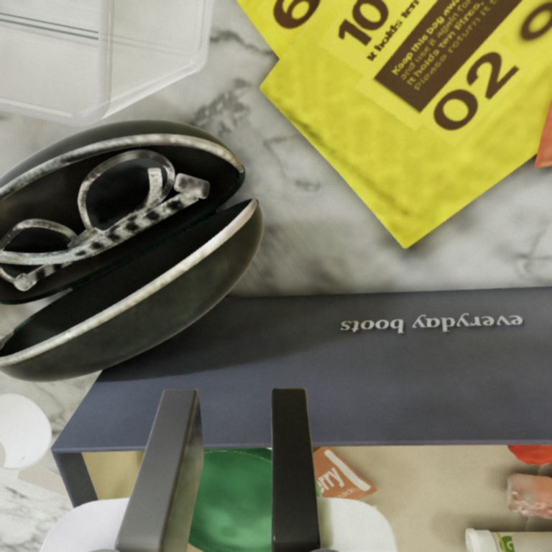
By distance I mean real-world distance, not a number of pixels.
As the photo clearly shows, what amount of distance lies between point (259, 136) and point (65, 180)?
0.100 metres

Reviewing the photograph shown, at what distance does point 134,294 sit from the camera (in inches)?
7.88

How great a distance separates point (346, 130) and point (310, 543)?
7.85 inches

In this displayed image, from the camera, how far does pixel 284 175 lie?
25.6 cm

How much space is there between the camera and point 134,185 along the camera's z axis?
0.786 feet

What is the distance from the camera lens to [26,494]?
387mm

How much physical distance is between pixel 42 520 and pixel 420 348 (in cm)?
34.6

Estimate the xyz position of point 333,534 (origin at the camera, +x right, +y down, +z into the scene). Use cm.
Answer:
(0.9, 3.9, 7.7)

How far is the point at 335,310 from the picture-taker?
264 mm

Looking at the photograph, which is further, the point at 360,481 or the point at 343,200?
the point at 360,481

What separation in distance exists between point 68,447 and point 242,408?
0.068 metres

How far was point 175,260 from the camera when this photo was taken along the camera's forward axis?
26.9 centimetres

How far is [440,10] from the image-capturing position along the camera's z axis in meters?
0.213

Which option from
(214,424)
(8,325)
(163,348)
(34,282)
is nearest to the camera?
(214,424)

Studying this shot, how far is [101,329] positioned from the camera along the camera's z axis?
20.5 cm

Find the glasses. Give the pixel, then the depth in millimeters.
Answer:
(51, 247), 264 millimeters

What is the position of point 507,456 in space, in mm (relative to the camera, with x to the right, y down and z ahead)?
(148, 115, 320)

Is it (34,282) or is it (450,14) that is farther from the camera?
(34,282)
